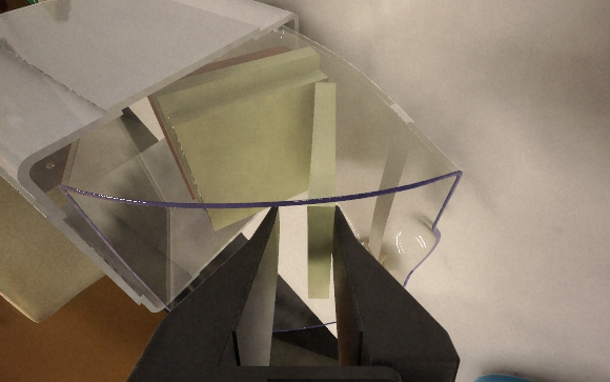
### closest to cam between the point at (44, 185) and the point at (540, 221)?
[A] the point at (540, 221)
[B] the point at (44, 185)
A

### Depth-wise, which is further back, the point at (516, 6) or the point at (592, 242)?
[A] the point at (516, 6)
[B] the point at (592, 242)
B

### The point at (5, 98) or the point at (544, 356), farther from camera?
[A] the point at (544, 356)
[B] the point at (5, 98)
A

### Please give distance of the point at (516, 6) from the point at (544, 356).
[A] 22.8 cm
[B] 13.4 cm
A

